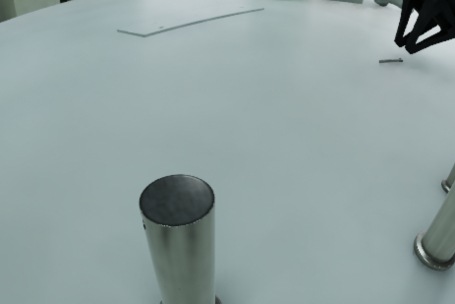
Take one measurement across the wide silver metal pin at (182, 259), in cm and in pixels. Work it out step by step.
Physical span ≈ 1.8 cm
Edge pixels: (151, 261), (215, 257)
Span in pixels = √((215 − 151)² + (261 − 257)²) = 64 px
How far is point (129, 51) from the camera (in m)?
0.375
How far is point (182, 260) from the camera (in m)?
0.085
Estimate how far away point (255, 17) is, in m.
0.527
